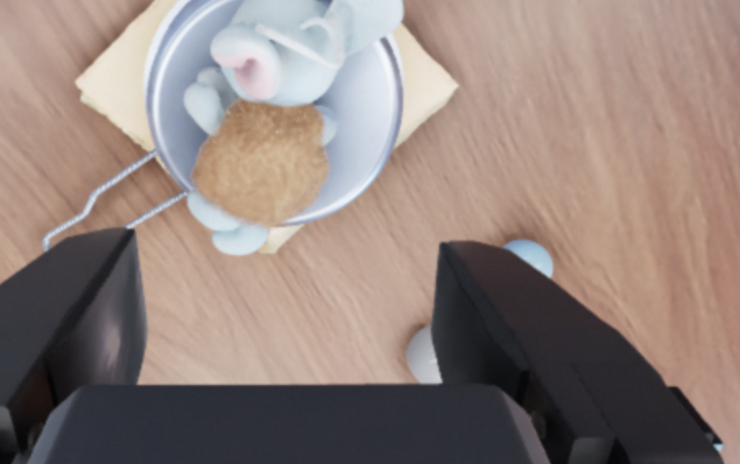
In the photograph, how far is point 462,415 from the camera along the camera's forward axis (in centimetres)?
3.4

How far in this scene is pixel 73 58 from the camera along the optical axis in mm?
205

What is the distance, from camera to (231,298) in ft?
0.853

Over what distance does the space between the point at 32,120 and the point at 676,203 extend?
0.906ft

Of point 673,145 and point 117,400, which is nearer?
point 117,400

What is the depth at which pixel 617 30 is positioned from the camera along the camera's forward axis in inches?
9.57

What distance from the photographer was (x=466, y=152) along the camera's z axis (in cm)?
25.2

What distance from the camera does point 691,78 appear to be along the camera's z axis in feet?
0.846

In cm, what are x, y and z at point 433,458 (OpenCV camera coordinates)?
(0.3, 1.1, 3.2)

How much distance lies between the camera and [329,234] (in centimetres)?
25.6

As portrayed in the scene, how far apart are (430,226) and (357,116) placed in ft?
0.257

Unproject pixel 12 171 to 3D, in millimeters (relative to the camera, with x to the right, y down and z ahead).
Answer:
(-143, -23, 218)

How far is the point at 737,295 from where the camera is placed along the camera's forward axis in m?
0.310

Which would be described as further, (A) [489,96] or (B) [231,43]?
(A) [489,96]

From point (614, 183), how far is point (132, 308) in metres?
0.231

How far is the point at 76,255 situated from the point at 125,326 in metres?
0.013

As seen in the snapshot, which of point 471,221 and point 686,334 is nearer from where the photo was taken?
point 471,221
